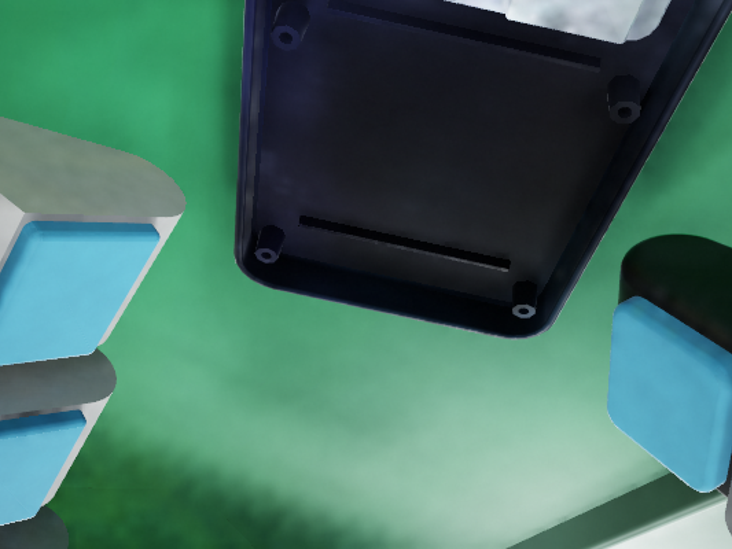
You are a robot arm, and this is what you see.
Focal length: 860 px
Let me know how far beyond pixel <469, 459> pixel <337, 542> sits along the viewing direction.
2.0 inches.

Report the depth value at pixel <653, 169>.
4.8 inches.

Give me the depth of pixel <569, 224>.
5.1 inches.

